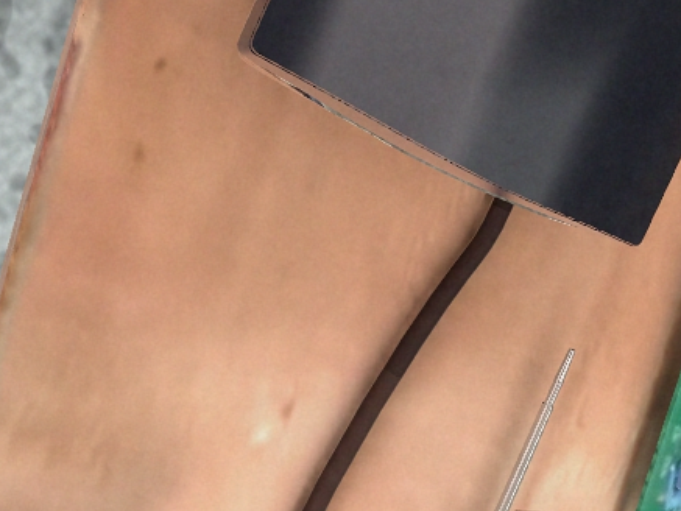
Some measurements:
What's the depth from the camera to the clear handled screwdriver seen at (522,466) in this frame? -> 21.0 cm
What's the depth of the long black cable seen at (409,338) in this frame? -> 19.7 cm
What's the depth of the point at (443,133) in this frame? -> 12.0 cm
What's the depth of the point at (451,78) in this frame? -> 11.9 cm
